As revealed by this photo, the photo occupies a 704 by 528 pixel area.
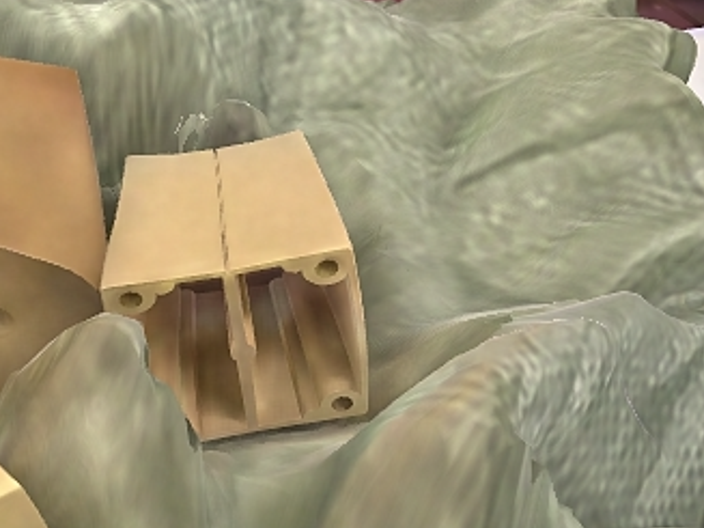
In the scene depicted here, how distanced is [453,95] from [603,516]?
0.151 metres

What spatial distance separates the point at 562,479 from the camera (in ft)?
1.038

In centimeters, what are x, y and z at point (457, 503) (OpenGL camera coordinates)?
(2.0, -4.5, -29.2)

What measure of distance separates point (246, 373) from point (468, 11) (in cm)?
15.9

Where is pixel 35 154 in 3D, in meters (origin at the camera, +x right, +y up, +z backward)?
(-0.072, 0.025, -0.348)

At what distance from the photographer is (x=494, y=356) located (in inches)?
11.90

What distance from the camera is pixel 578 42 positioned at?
42.7cm

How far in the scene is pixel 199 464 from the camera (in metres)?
0.312

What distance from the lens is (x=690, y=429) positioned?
0.348 m

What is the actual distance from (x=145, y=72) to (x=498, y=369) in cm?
14.2

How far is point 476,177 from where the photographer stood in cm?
41.7

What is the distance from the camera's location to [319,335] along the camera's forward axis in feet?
1.229

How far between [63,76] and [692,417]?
0.549 feet

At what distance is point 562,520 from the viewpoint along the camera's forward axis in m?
0.305
